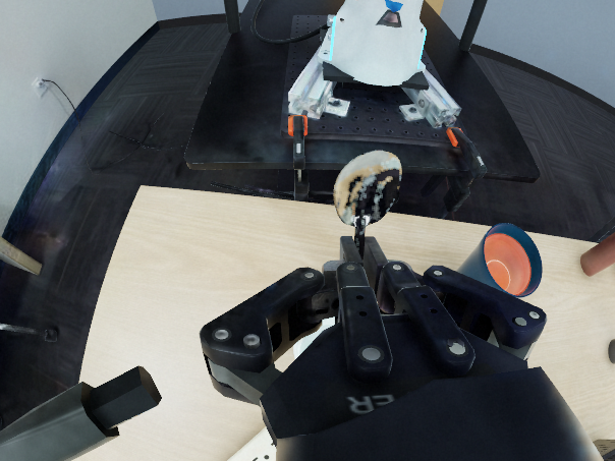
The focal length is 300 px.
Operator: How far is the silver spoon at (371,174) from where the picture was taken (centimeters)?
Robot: approx. 14.7 cm
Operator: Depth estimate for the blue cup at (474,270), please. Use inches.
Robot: approx. 11.1 in
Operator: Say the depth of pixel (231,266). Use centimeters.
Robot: approx. 37.8 cm
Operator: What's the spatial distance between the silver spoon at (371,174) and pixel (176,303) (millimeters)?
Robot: approx. 311 mm
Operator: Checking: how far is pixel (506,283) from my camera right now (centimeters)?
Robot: approx. 29.7 cm
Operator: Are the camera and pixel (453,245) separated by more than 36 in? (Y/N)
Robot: N
